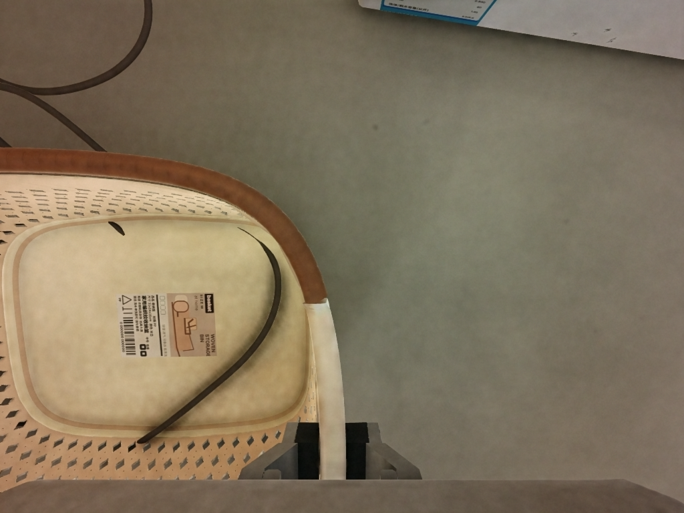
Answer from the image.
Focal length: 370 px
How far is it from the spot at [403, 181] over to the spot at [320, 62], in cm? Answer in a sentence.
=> The Euclidean distance from the spot at [403, 181] to the spot at [320, 62] measures 11.1 cm.
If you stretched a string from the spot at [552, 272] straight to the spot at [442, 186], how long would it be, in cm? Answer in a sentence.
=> Measured point to point, the spot at [552, 272] and the spot at [442, 186] are 11.7 cm apart.
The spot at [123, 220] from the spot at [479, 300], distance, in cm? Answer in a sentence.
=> The vector from the spot at [123, 220] to the spot at [479, 300] has a length of 29.6 cm.
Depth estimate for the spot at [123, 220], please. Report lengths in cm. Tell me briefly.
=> The scene depth at the spot at [123, 220] is 29.6 cm.
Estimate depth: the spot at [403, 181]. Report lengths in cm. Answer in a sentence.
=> Judging by eye, the spot at [403, 181] is 29.7 cm from the camera.
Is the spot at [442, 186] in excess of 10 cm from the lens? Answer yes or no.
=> yes
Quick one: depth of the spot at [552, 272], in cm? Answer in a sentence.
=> The spot at [552, 272] has a depth from the camera of 30.8 cm.
